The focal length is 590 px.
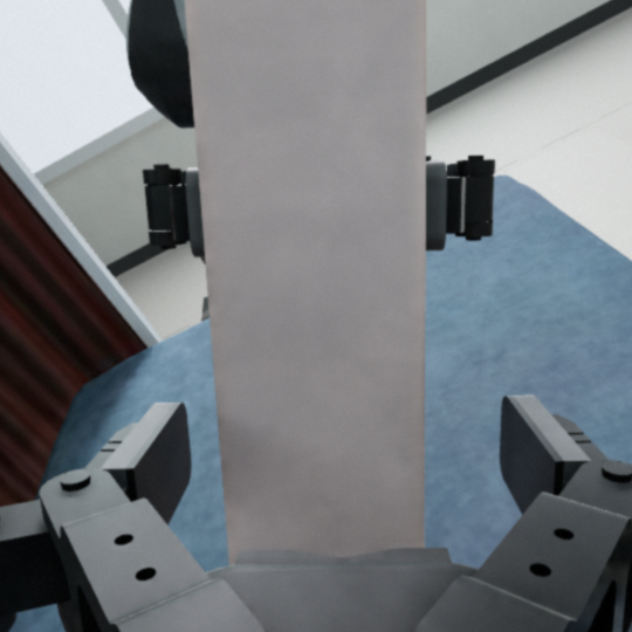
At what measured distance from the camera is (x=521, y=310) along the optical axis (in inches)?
23.20

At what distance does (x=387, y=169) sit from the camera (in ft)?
0.445

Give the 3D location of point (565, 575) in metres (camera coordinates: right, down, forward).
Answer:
(0.030, 0.031, 0.070)

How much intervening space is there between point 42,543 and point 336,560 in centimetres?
5.2

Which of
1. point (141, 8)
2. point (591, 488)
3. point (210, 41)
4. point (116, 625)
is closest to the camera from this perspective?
point (116, 625)

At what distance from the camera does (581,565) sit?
71 millimetres

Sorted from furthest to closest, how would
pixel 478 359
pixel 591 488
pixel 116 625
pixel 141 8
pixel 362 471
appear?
pixel 478 359 > pixel 141 8 > pixel 362 471 > pixel 591 488 > pixel 116 625

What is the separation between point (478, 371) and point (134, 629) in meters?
0.520

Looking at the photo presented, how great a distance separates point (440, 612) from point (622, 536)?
0.032 meters

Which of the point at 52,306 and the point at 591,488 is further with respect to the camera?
the point at 52,306

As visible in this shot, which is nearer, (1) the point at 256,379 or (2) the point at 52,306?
(1) the point at 256,379

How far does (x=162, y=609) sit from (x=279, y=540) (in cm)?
9.8

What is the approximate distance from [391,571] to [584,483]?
0.040 metres

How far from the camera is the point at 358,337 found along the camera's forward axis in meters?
0.145

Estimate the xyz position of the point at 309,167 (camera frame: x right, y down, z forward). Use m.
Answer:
(-0.001, -0.034, 0.136)

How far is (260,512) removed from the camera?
0.511ft

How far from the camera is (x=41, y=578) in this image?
102 millimetres

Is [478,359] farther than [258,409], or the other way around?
[478,359]

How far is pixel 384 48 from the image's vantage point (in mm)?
130

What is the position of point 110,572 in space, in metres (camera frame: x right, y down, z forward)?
(-0.025, 0.032, 0.074)

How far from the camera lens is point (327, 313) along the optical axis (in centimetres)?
14.3

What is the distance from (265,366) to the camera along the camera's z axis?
147mm

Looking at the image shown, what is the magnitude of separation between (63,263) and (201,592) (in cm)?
84.0
